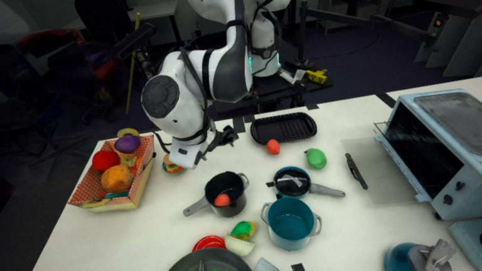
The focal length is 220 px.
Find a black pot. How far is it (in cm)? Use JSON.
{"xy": [239, 185], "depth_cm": 69.5}
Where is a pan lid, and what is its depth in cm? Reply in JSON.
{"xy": [289, 187], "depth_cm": 65.8}
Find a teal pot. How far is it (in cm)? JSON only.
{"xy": [289, 223], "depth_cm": 61.7}
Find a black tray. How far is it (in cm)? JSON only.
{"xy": [277, 128], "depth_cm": 91.1}
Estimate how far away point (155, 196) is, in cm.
73.9
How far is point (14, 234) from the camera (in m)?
1.571
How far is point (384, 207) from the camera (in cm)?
62.3
